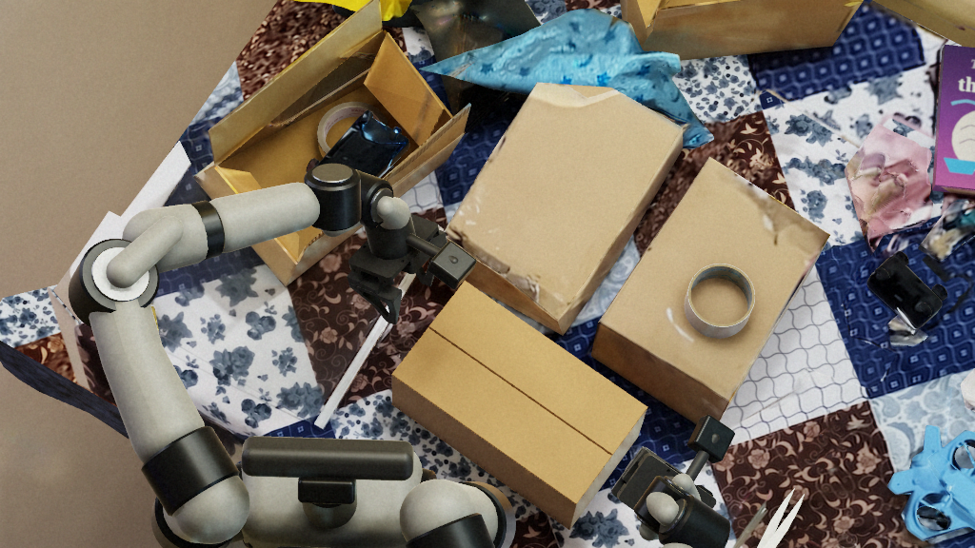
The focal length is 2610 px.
Input: Planning a pinch grasp on the crumpled pink packaging: how wide is it (m)? Roughly is fine.
Output: 0.1 meters
Input: distance the crumpled pink packaging seen at (881, 172) and the closed cardboard box seen at (565, 419)
Options: 0.6 meters | 0.8 meters
Output: 0.6 meters
Input: In this picture, how far from the camera is the tan box seen at (667, 363)?
Options: 3.2 meters | 5.3 meters
Output: 3.2 meters
Input: depth of the small crumpled wrapper seen at (937, 244)
Options: 7.1 meters | 3.4 meters | 15.0 meters
Output: 3.4 meters
Input: Guess how far the crumpled pink packaging is from the lens.
Options: 3.4 meters | 1.7 meters | 6.8 meters
Output: 3.4 meters
Input: What is the longest dimension of the closed cardboard box seen at (565, 419)?
Options: 0.4 meters | 0.3 meters
Output: 0.3 meters
